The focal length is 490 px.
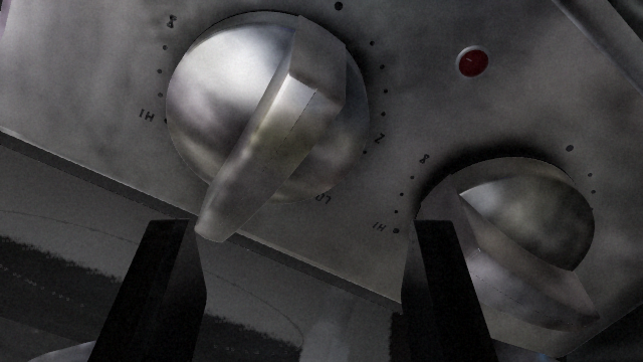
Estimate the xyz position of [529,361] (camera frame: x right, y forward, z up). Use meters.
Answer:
(0.029, 0.068, -0.025)

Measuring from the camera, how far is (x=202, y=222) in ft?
0.384

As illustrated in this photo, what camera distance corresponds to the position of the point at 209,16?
0.401 feet

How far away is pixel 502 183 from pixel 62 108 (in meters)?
0.122

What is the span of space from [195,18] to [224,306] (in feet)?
0.587

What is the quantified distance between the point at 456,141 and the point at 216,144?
0.068 m

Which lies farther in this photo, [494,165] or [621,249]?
[621,249]

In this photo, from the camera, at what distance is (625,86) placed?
0.432 ft

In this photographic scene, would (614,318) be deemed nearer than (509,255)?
No

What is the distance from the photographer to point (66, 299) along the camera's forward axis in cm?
36.3

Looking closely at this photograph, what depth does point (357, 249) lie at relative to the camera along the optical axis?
6.56 inches

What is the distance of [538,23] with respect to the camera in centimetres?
12.2

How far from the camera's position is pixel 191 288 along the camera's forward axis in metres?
0.089

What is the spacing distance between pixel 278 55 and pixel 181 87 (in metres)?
0.025

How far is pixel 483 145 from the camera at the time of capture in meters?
0.143

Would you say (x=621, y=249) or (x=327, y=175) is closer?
(x=327, y=175)

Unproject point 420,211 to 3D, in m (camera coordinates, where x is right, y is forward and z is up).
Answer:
(0.030, 0.149, -0.009)
